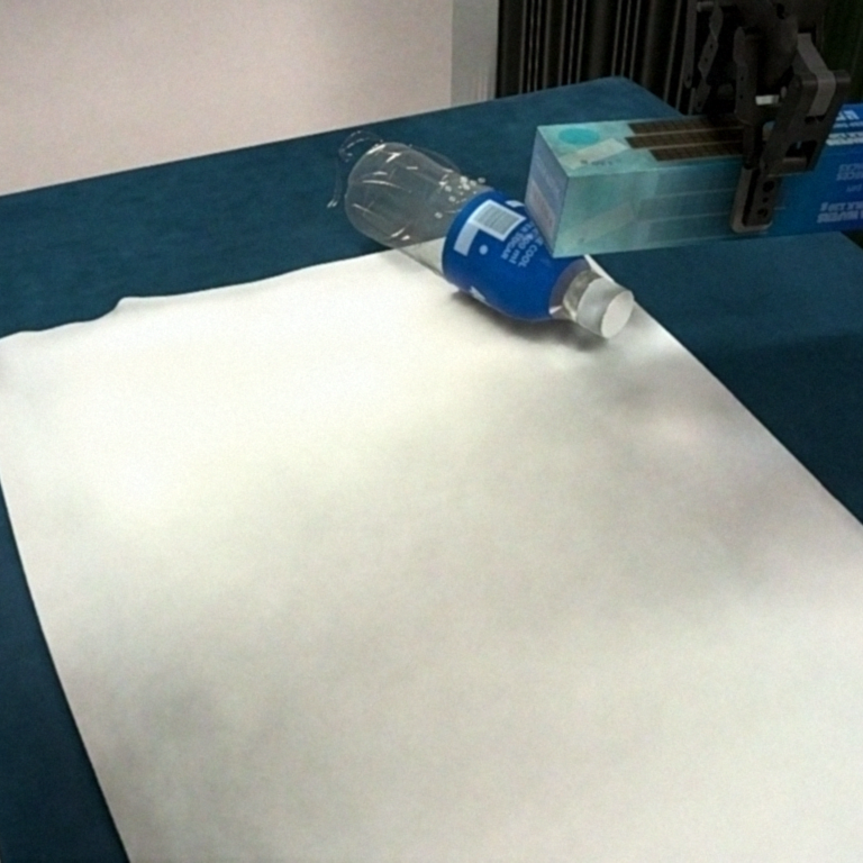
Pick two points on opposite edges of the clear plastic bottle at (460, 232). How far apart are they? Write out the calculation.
True size ≈ 6.4 cm
Edge pixels: (436, 275), (488, 184)
Size in the image = √((488 − 436)² + (275 − 184)²) = 105 px
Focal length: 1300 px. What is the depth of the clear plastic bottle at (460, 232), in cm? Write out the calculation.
Distance from the camera = focal length × true size / size in the image = 1300 × 6.4 / 105 = 79.2 cm
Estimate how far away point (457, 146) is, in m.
0.968
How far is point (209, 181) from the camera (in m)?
0.921
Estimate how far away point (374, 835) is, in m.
0.518
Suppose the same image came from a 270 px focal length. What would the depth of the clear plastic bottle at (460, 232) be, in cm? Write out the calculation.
Distance from the camera = focal length × true size / size in the image = 270 × 6.4 / 105 = 16.5 cm
